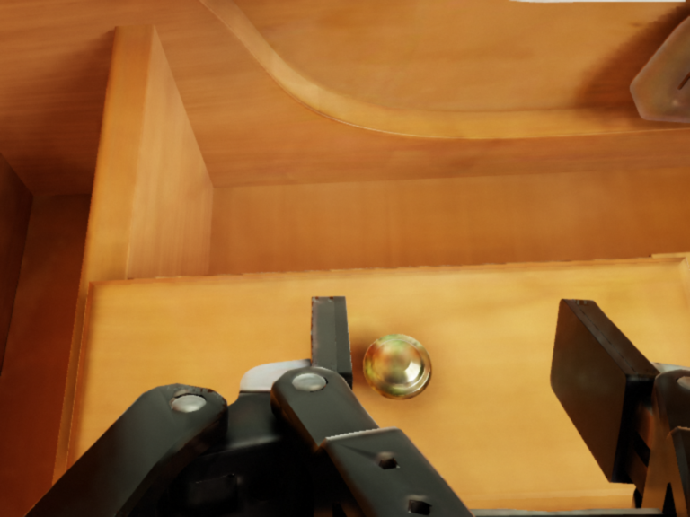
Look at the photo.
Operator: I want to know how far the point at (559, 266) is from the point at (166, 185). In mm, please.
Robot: 184
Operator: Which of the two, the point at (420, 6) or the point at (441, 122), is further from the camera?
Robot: point at (441, 122)
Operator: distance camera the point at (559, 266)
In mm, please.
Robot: 270
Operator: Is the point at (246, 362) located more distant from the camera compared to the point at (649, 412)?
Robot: yes
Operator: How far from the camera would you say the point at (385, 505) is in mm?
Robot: 88
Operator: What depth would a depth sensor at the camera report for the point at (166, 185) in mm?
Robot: 361
